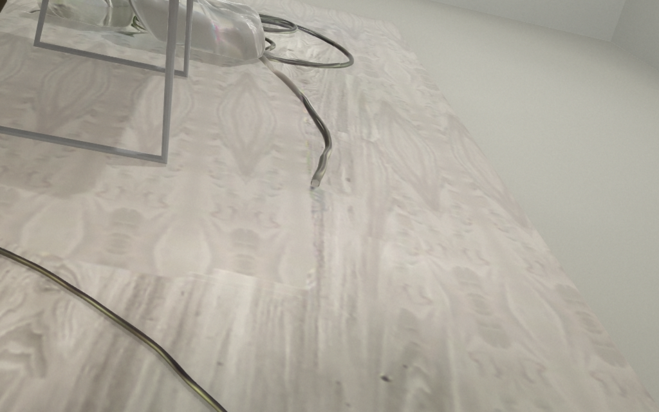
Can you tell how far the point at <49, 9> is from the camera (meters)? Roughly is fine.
Estimated at 1.9 meters.
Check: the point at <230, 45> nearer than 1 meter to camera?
nope
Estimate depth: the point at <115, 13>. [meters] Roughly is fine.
Maybe 1.9 meters.
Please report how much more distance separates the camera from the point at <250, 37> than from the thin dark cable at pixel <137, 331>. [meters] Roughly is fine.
About 1.0 meters.
